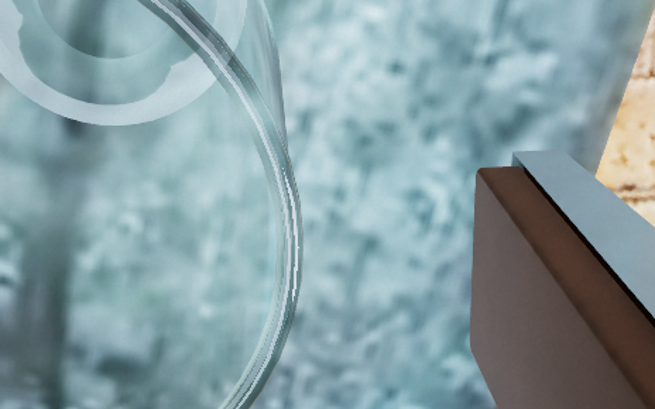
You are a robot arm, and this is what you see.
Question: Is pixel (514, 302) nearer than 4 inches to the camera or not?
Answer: yes

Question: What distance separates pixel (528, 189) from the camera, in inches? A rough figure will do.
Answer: 3

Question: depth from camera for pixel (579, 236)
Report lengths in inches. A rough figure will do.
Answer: 3

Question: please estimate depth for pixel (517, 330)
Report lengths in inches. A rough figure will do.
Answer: 3

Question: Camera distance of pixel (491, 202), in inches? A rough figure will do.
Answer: 3

